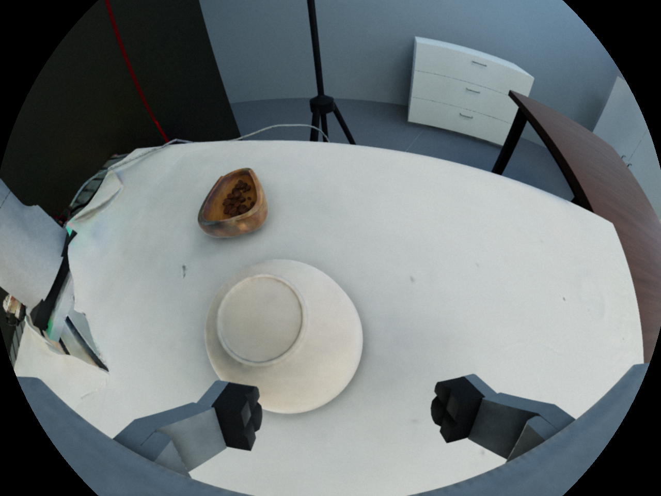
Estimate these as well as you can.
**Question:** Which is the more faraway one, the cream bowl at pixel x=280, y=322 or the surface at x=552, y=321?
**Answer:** Probably the surface at x=552, y=321.

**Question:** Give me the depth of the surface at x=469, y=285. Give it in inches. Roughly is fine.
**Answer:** Close to 7 in.

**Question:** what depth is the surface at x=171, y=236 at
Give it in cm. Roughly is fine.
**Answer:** Close to 23 cm.

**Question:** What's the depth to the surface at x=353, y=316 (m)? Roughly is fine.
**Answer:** I'd estimate 0.15 m.

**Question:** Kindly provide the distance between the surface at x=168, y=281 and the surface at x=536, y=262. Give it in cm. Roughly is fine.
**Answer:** Roughly 39 cm.

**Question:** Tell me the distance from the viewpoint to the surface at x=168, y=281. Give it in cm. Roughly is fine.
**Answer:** 20 cm.

